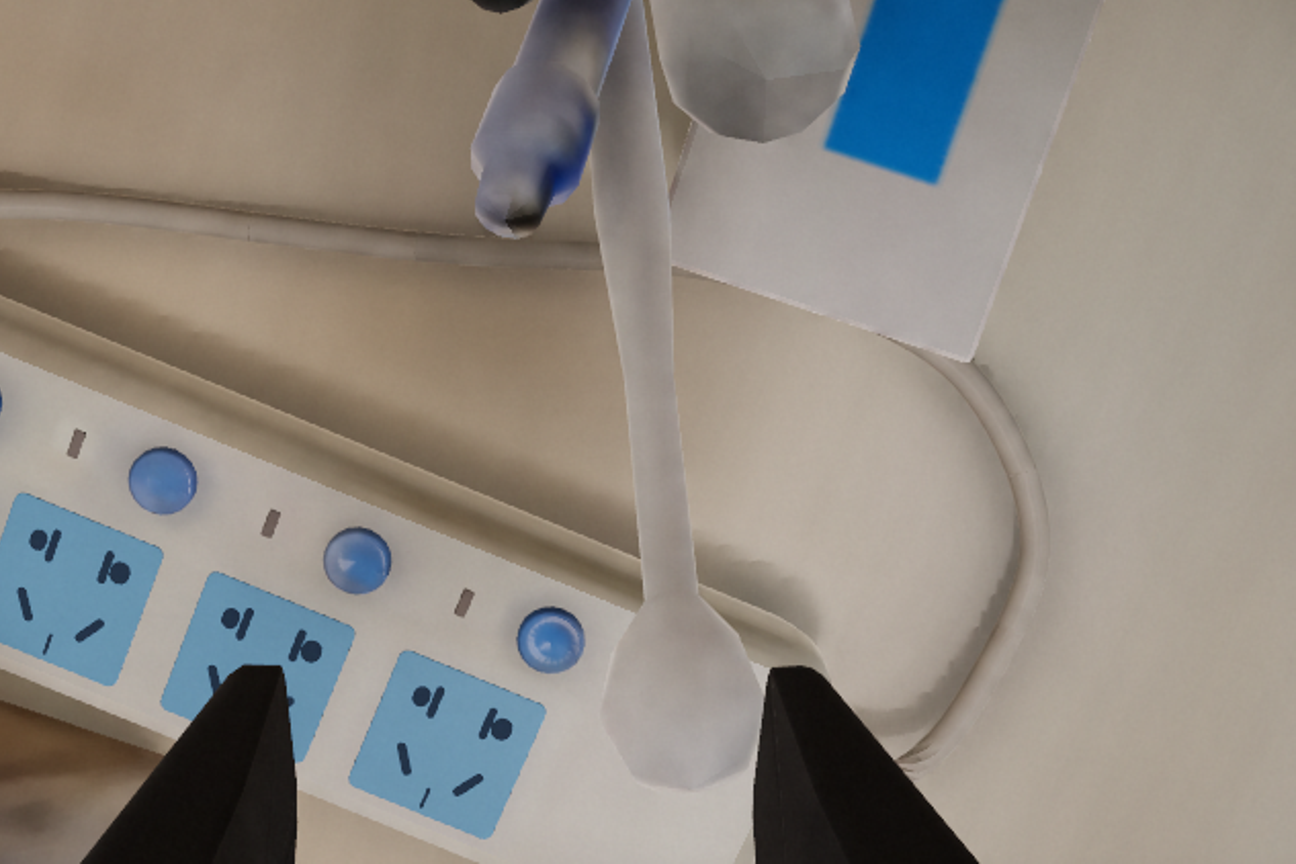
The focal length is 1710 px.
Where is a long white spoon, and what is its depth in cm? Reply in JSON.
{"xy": [688, 723], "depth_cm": 16.4}
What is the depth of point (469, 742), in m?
0.35
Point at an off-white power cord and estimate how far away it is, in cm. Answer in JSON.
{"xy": [17, 199], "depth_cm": 35.6}
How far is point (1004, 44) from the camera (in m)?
0.25
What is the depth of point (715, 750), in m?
0.16
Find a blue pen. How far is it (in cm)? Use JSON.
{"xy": [539, 168], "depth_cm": 19.2}
